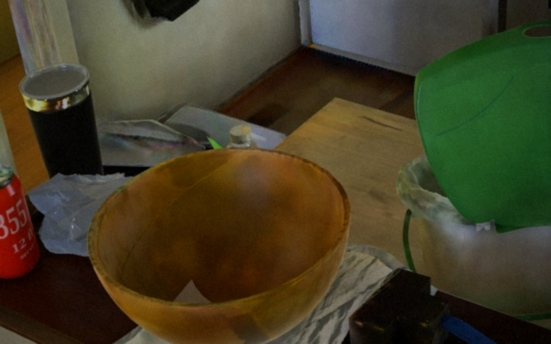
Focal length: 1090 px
<question>the black tumbler @ column 69, row 133 further than 7 feet from cam
Write 1 for yes and 0 for no.</question>
<answer>0</answer>
<question>the wooden bowl @ column 215, row 284 further than 2 feet from cam
Write 1 for yes and 0 for no.</question>
<answer>1</answer>
<question>the surface at column 305, row 227 further than 2 feet from cam
Write 1 for yes and 0 for no.</question>
<answer>1</answer>
<question>the surface at column 143, row 226 further than 2 feet from cam
Write 1 for yes and 0 for no.</question>
<answer>1</answer>
<question>the surface at column 541, row 311 further than 2 feet from cam
Write 1 for yes and 0 for no.</question>
<answer>1</answer>
<question>the surface at column 457, row 129 further than 5.1 feet from cam
Write 1 for yes and 0 for no.</question>
<answer>0</answer>
